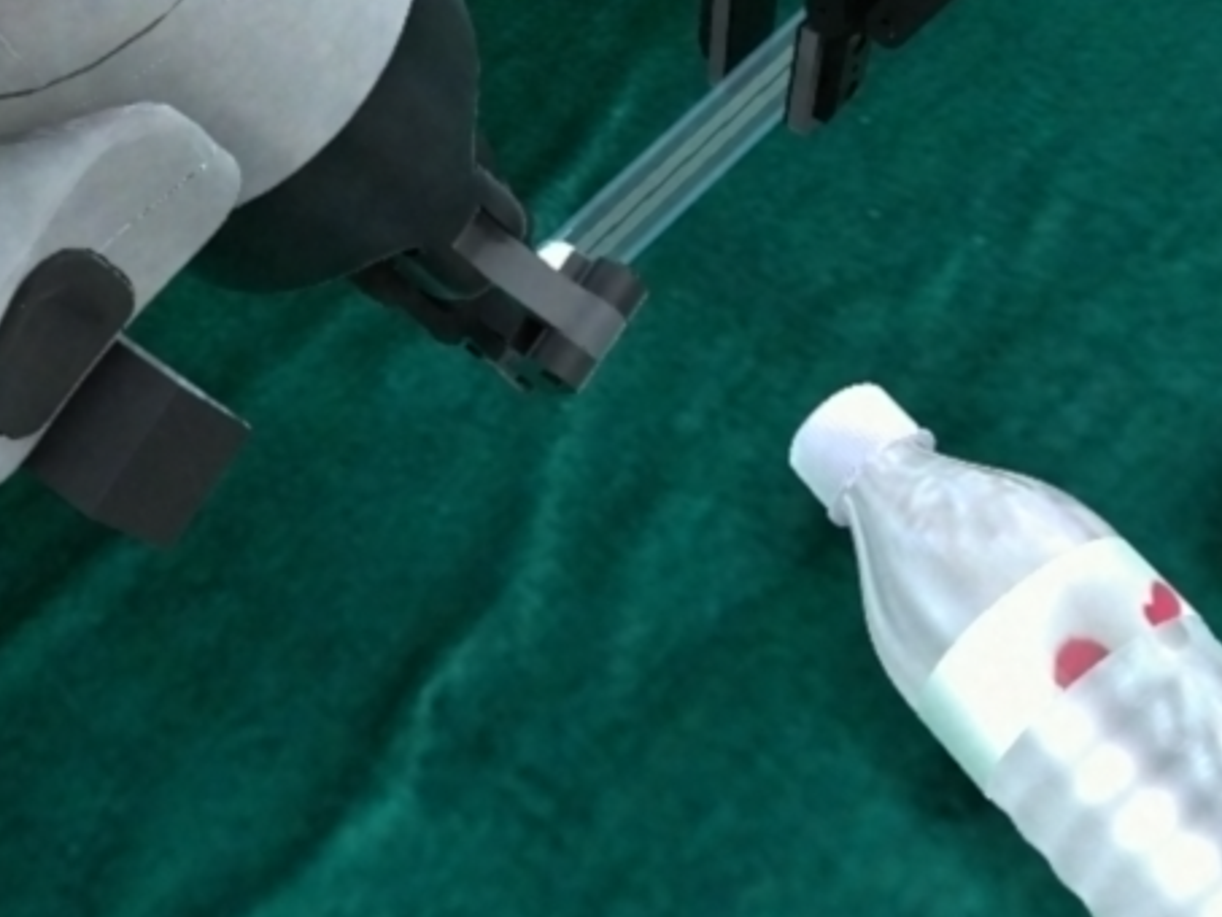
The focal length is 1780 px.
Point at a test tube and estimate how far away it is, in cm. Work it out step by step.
Location: (724, 130)
Edges: (669, 129), (715, 180)
Size in pixels = sqrt((715 - 669)^2 + (180 - 129)^2) = 69 px
Actual size ≈ 1.8 cm
Distance = focal length * actual size / size in pixels = 1780 * 1.8 / 69 = 46.4 cm
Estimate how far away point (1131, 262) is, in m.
0.567
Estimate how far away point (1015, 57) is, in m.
0.617
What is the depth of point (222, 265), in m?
0.311
